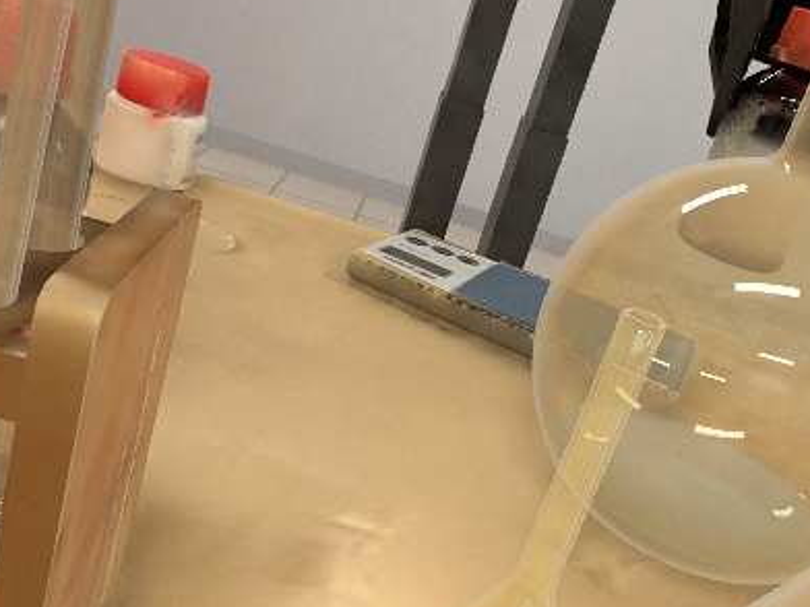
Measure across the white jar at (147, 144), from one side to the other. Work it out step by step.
True size ~ 3.5 cm
Edges: (138, 185), (156, 110)
Apparent size = sqrt((156 - 138)**2 + (185 - 110)**2) = 77 px
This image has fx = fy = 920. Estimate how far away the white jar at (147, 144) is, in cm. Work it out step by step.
Distance = focal length * true size / apparent size = 920 * 3.5 / 77 = 41.8 cm
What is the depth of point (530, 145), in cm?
97.0
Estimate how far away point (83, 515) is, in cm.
12.9
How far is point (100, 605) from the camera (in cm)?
16.6
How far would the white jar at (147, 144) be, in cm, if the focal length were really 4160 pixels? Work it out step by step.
Distance = focal length * true size / apparent size = 4160 * 3.5 / 77 = 189.1 cm
